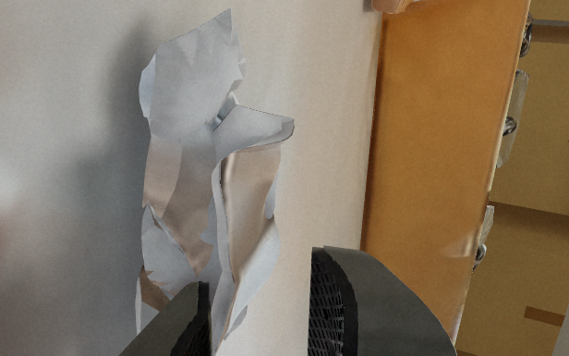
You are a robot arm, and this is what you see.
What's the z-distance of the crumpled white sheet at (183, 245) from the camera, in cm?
13.5 centimetres
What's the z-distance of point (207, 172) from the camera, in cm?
12.8 centimetres
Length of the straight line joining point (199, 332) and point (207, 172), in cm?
4.2 centimetres
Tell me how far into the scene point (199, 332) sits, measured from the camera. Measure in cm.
10.5 centimetres
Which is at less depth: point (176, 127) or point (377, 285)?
point (377, 285)
